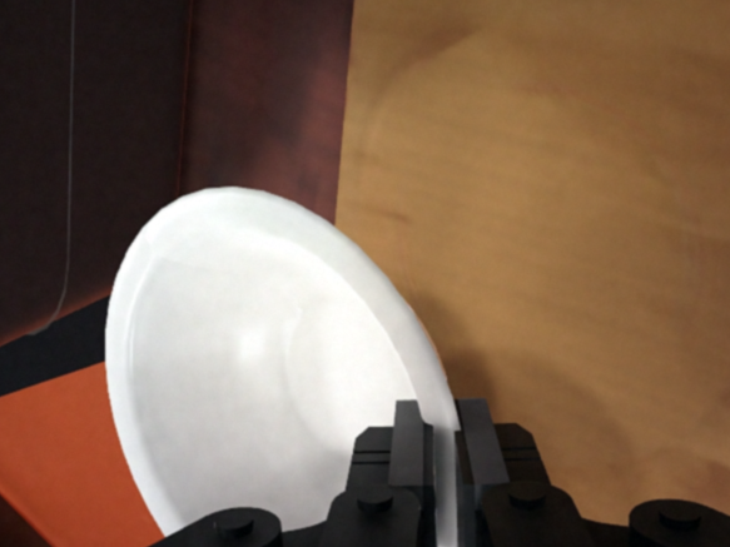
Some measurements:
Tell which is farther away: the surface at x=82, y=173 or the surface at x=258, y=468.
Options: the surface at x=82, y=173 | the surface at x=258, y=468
the surface at x=82, y=173
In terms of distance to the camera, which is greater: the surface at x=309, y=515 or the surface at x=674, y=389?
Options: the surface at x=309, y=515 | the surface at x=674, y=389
the surface at x=674, y=389
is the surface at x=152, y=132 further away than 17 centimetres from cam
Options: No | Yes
Yes
